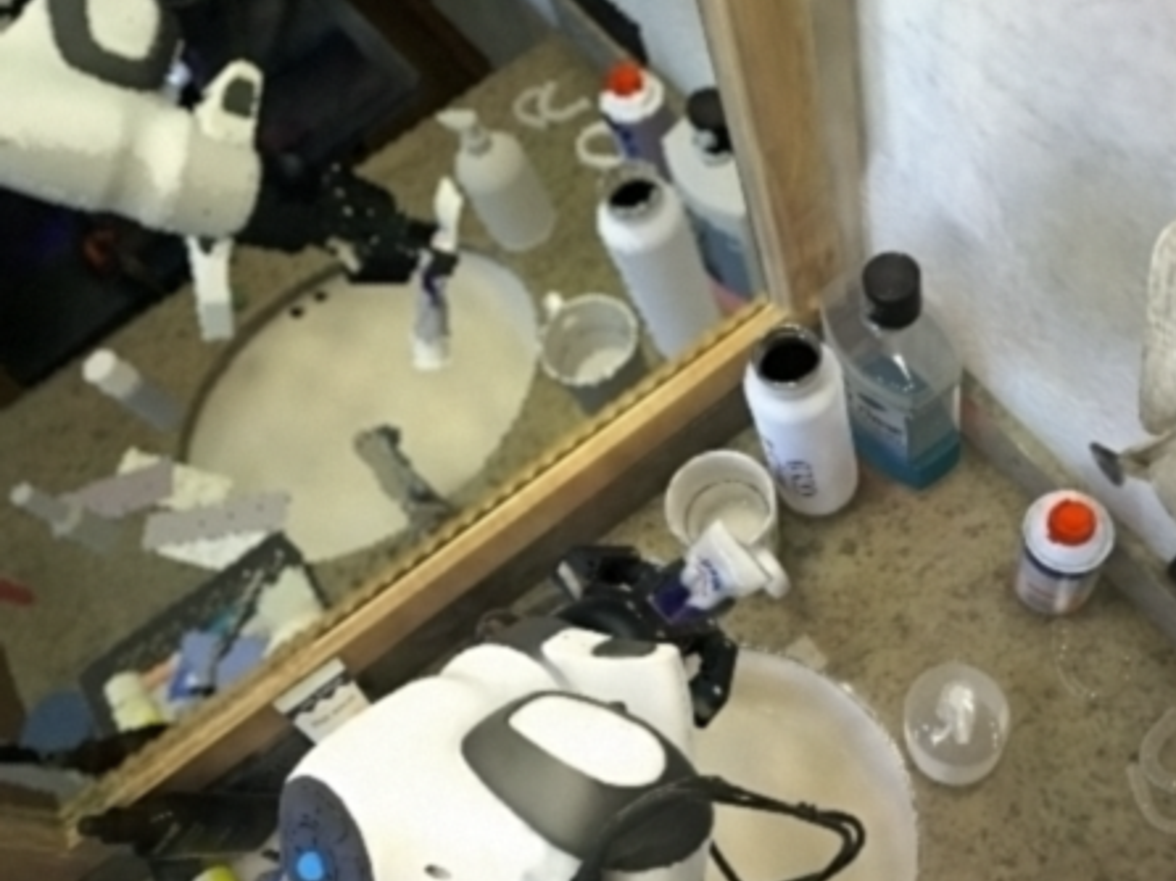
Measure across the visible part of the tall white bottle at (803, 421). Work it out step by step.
Physical span ~ 6.7 cm
Opposite edges: (759, 430), (845, 413)
Span in pixels = sqrt((845 - 759)**2 + (430 - 413)**2) = 88 px
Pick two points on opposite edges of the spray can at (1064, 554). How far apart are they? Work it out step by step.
Physical span ~ 6.3 cm
Opposite edges: (1020, 532), (1099, 572)
Span in pixels = sqrt((1099 - 1020)**2 + (572 - 532)**2) = 89 px
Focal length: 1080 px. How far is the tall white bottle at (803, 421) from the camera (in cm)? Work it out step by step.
Depth = focal length * physical span / span in pixels = 1080 * 6.7 / 88 = 82.2 cm
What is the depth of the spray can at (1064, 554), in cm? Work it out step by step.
Depth = focal length * physical span / span in pixels = 1080 * 6.3 / 89 = 76.4 cm
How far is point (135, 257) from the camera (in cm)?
52.2
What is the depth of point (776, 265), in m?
0.850
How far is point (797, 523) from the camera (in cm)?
97.6
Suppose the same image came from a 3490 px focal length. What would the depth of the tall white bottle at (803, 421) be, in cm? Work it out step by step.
Depth = focal length * physical span / span in pixels = 3490 * 6.7 / 88 = 265.7 cm
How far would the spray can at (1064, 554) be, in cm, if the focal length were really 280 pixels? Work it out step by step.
Depth = focal length * physical span / span in pixels = 280 * 6.3 / 89 = 19.8 cm
